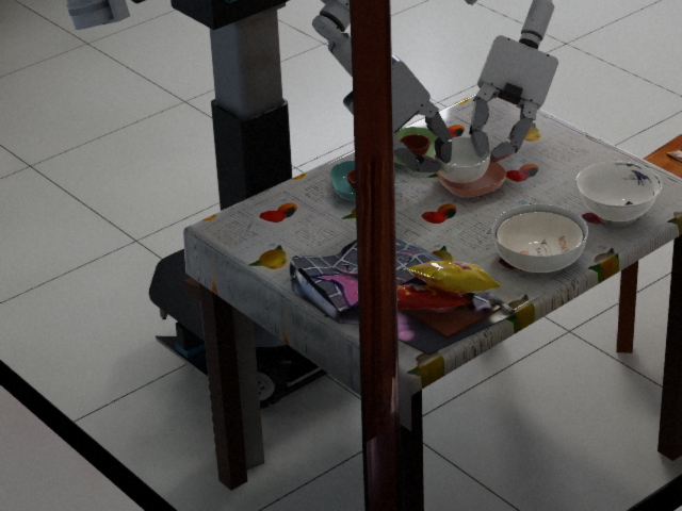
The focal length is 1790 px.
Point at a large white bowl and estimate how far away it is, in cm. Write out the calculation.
Location: (540, 264)
Edges: (493, 238), (587, 238)
Size in pixels = 587 - 493 = 94 px
Physical size ≈ 19.8 cm
Depth = focal length × physical size / size in pixels = 1790 × 19.8 / 94 = 377.0 cm
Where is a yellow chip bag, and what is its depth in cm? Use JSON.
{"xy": [464, 280], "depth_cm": 355.1}
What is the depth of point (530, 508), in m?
4.24
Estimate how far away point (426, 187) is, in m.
4.04
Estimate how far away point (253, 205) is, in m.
4.01
